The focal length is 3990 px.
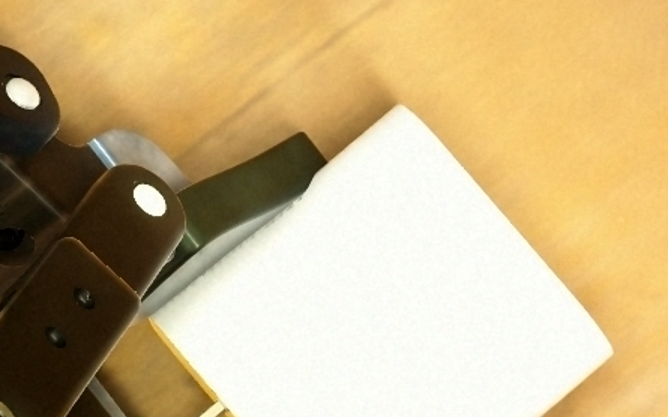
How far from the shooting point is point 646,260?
520mm

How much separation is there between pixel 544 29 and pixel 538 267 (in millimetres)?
44

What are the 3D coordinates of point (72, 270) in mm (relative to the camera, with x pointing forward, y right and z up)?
(441, -29, -7)

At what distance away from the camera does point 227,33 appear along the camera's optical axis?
0.524 meters

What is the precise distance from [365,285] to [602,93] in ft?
0.166

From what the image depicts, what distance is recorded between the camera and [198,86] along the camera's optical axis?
52.3 cm

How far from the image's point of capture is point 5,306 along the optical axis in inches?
17.18

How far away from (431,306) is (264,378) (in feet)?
0.073

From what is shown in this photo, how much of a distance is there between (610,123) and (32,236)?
0.304 ft

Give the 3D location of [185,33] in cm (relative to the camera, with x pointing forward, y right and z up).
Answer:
(52.4, -2.0, 2.3)

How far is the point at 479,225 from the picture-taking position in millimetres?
493

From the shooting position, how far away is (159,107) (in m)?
0.523

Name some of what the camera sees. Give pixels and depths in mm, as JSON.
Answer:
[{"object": "white charging block", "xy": [373, 260], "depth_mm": 492}]

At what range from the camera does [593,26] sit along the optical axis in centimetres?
52.4

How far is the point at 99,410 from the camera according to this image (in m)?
0.438
